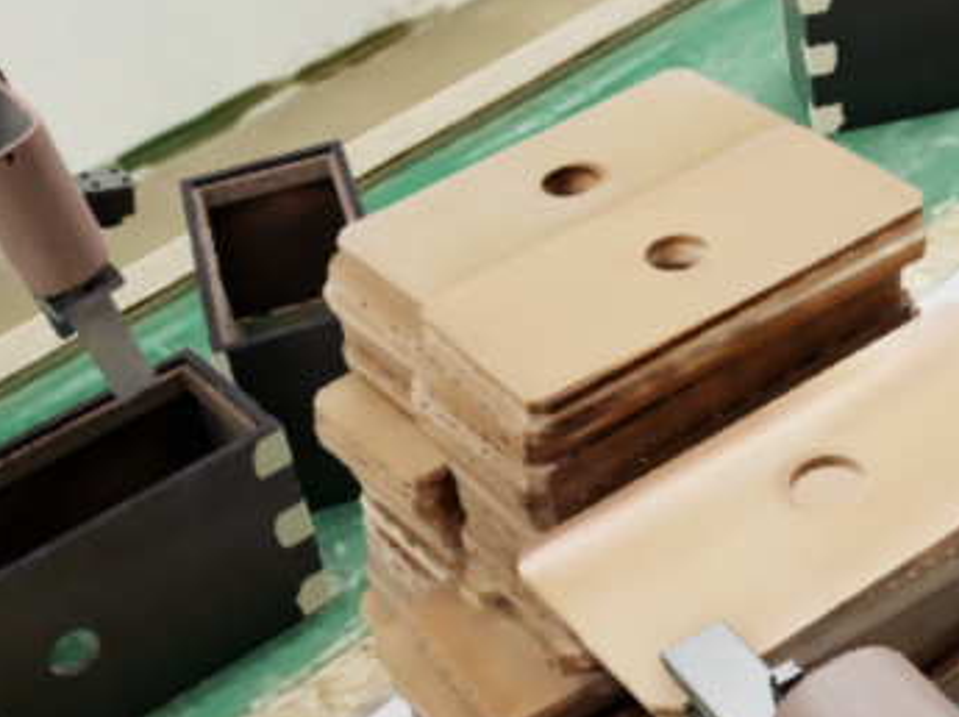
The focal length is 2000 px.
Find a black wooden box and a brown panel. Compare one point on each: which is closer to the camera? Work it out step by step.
Black wooden box: pixel (229, 540), depth ~ 108.9 cm
Brown panel: pixel (629, 587), depth ~ 62.8 cm
Comparison: 62.8 < 108.9
Answer: brown panel
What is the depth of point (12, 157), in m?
0.93
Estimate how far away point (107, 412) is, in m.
1.12
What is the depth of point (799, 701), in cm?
48.9
